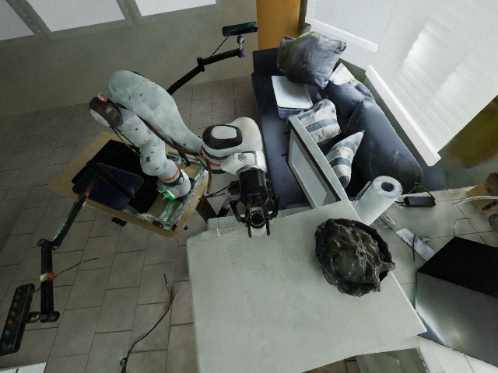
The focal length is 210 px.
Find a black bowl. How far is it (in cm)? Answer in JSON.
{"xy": [359, 249], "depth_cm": 48.6}
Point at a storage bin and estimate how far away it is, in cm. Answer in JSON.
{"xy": [285, 99], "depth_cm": 189.8}
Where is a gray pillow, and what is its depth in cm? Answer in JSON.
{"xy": [322, 53], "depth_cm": 153.5}
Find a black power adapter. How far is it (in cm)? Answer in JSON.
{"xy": [430, 203], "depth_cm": 90.0}
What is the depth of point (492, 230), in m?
0.846
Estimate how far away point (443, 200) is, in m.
0.933
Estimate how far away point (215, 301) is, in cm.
53.4
